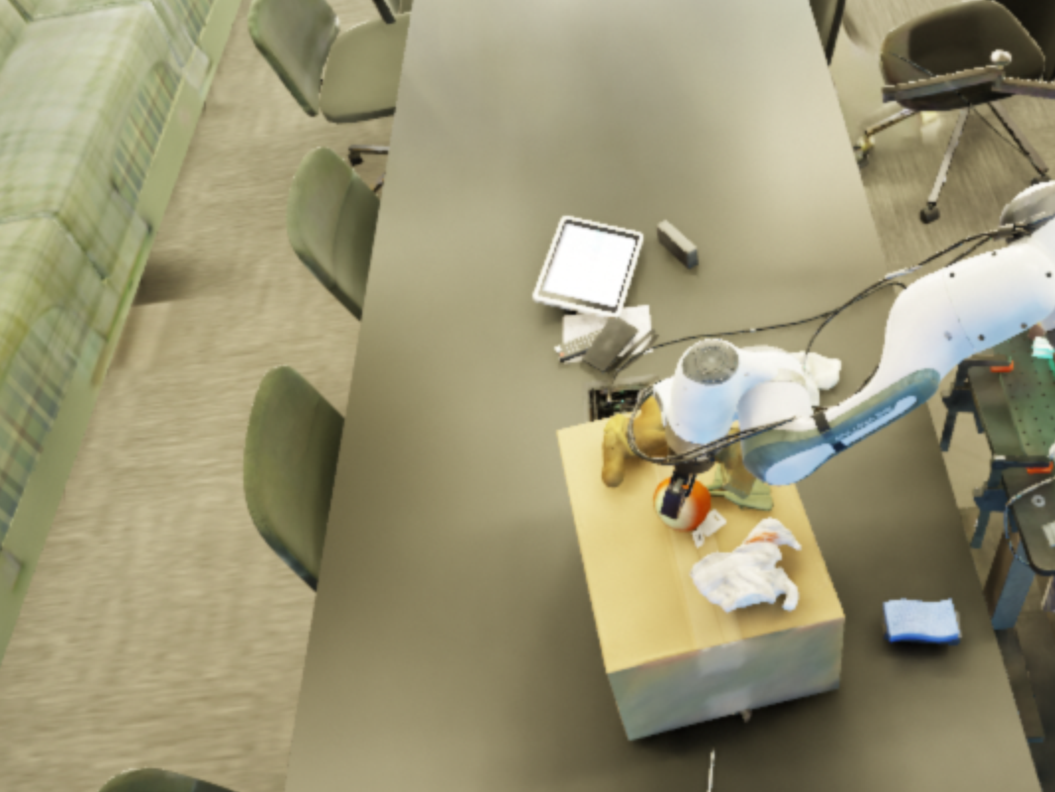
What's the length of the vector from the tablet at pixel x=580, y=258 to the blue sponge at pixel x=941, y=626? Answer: 1.14 m
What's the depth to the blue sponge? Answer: 1.63 m
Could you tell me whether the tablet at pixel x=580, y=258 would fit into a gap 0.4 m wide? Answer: yes
